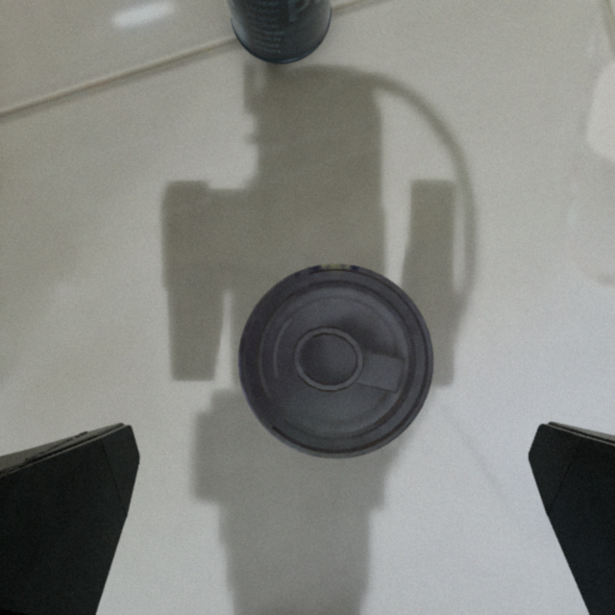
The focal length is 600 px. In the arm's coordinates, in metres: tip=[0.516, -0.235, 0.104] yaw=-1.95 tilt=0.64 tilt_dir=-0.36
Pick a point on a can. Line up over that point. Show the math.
Can: pixel (313, 336)
Going straight down, the gripper lands at: (330, 388)
Gap right in the image ≈ -0.005 m
Gap up in the image ≈ 0.014 m
Image right, in the arm's axes = (cos(yaw), sin(yaw)) = (cos(-1.95), sin(-1.95)) = (-0.370, -0.929)
Image up, in the arm's axes = (-sin(yaw), cos(yaw)) = (0.929, -0.370)
Move = gap right * image right + gap up * image up = -0.005 * (-0.370, -0.929) + 0.014 * (0.929, -0.370) = (0.015, -0.001) m
New position = tip + move = (0.516, -0.235) + (0.015, -0.001) = (0.531, -0.236) m
Distance to move = sqrt(0.015^2 + (-0.001)^2) = 0.015 m
Lined up already (within 0.02 m)? 0.015 < 0.02, so yes
